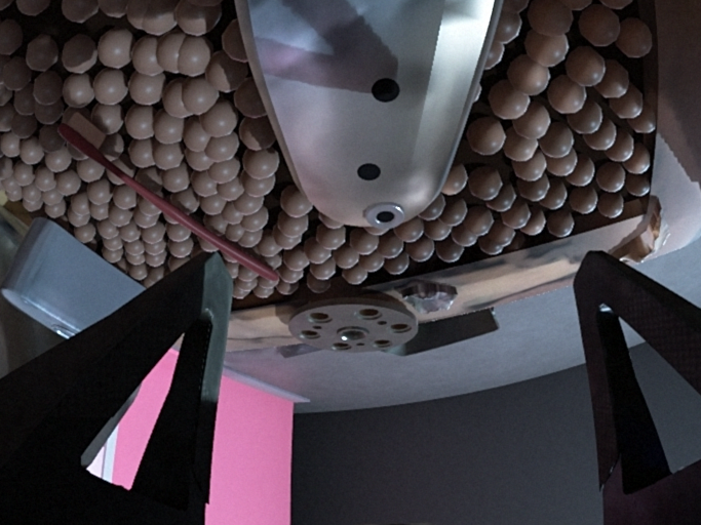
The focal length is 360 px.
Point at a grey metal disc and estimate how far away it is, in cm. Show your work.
Pixel: (351, 321)
Edge pixels: (288, 323), (417, 323)
Span in pixels = 417 − 288 = 129 px
Physical span ≈ 11.1 cm
Distance from the camera = focal length × physical span ÷ span in pixels = 360 × 11.1 ÷ 129 = 31.0 cm
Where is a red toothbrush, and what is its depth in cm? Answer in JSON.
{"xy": [82, 137], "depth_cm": 13.6}
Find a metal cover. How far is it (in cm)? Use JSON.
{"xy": [365, 64], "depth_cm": 10.3}
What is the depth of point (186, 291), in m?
0.066
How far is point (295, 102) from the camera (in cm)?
11.4
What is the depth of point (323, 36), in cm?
9.5
